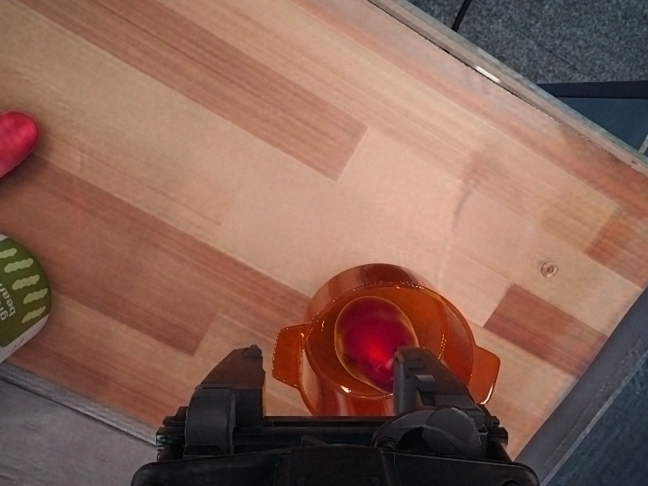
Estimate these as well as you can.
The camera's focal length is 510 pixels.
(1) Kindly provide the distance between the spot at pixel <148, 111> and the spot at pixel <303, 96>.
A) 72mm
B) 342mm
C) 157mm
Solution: A
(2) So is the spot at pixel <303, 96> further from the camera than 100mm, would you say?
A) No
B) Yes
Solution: B
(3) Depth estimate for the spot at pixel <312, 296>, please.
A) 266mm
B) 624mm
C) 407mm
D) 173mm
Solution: A
